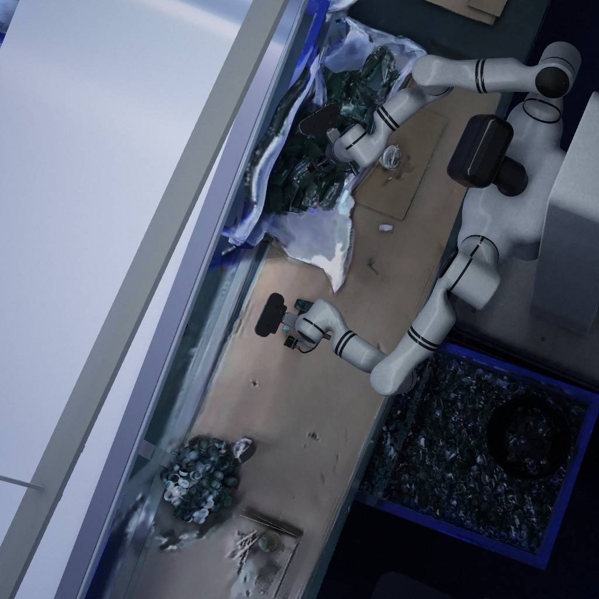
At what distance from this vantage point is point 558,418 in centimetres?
450.1

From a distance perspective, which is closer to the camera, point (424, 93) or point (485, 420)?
point (424, 93)

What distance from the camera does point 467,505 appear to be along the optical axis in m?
4.51

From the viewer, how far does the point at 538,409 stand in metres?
4.53

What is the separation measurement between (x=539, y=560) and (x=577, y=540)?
1.919ft

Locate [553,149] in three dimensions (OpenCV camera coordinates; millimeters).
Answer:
(520, -307, 3943)

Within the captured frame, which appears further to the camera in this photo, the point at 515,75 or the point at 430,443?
the point at 430,443

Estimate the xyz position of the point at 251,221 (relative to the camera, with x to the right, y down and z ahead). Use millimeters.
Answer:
(-107, -171, 4255)

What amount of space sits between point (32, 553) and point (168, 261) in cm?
48.1

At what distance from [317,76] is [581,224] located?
1014 millimetres

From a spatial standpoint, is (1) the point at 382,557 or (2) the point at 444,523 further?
(1) the point at 382,557

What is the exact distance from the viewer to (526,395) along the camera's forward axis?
14.896 feet

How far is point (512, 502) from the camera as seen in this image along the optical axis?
14.793ft

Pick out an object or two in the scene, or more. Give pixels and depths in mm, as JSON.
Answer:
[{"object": "white plastic bag", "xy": [334, 232], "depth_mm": 4359}, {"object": "black bowl", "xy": [529, 402], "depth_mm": 4513}, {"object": "small clear round container", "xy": [392, 156], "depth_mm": 4349}]

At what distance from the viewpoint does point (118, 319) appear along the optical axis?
9.448ft

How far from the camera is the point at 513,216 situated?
3.92m

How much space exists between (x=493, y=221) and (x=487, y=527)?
0.90 meters

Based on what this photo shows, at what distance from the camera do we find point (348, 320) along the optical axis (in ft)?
14.21
